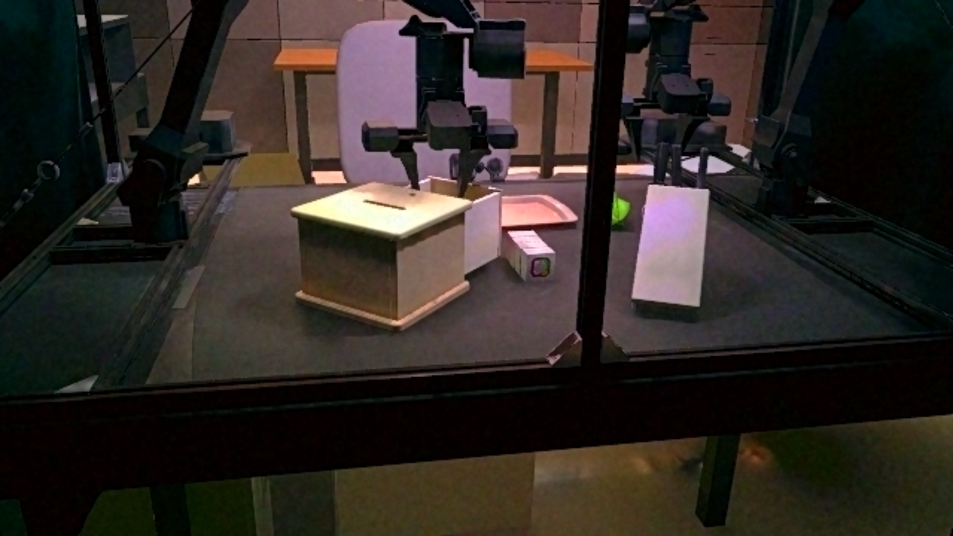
* **the white block at column 676, row 262 width estimate (millimeters):** 72
* **the white block at column 676, row 262 length estimate (millimeters):** 145
* **the pink tray range from camera (millimeters):** 1211
* **the pink tray at column 535, row 215 distance from the white block at column 676, row 262 (millimeters):** 389
* **the white block at column 676, row 262 distance from viewpoint (millimeters):** 854
